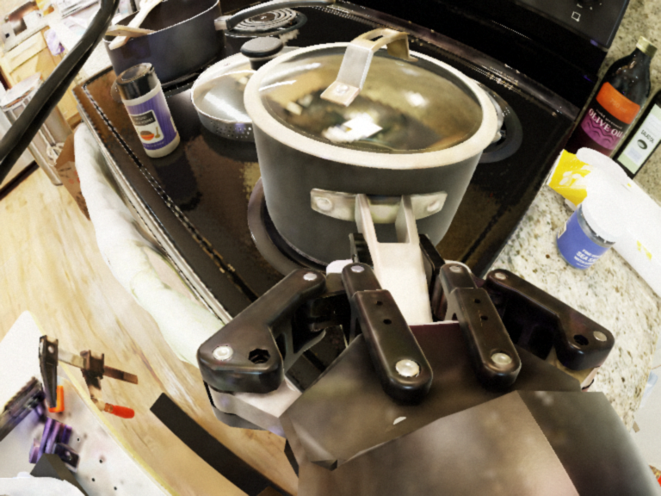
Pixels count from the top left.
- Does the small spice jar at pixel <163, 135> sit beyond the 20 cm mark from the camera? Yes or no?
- yes
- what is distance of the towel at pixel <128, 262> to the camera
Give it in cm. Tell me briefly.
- Estimated at 34.6 cm.
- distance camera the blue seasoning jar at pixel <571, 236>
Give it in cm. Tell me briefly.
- Around 33.3 cm.
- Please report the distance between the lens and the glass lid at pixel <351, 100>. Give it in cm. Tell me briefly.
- Depth: 18.0 cm.
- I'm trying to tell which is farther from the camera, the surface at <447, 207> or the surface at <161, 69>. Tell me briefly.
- The surface at <161, 69>.
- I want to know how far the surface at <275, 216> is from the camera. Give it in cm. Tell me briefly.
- Maybe 25.5 cm.
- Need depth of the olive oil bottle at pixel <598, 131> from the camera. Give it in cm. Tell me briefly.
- The depth is 38.4 cm.
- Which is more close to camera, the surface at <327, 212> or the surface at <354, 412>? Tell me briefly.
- That's the surface at <354, 412>.
